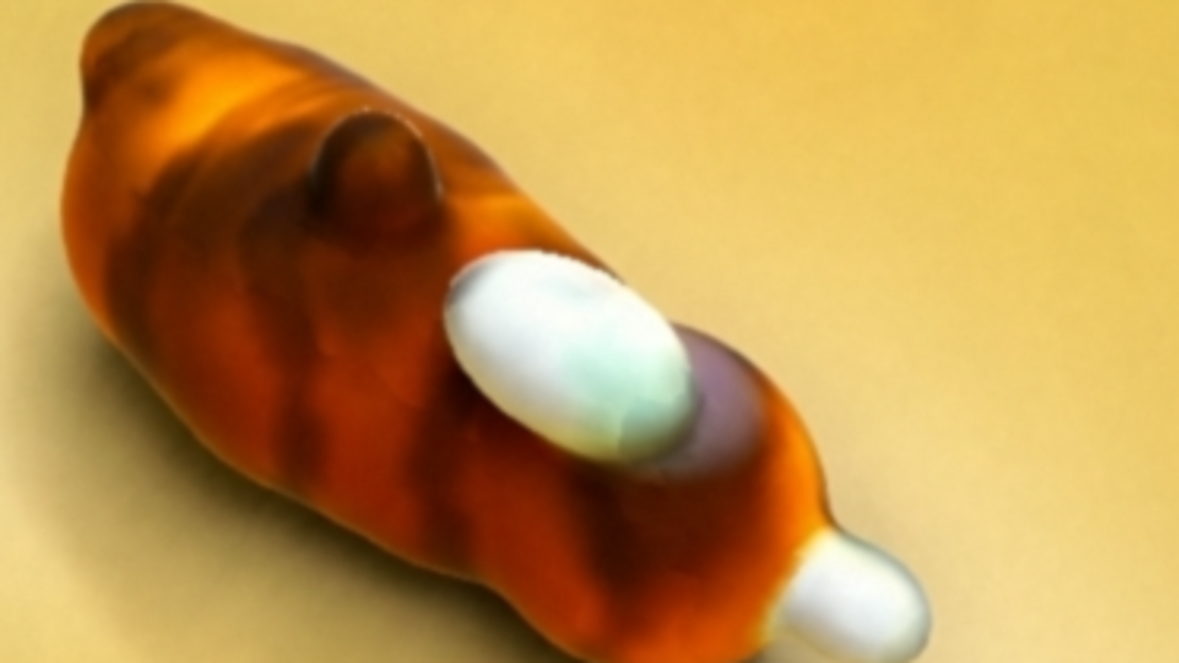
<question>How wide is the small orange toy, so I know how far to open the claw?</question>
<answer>~0.027 metres</answer>
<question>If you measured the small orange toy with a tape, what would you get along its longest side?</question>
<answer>~0.072 metres</answer>
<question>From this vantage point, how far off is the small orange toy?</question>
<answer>~0.124 metres</answer>
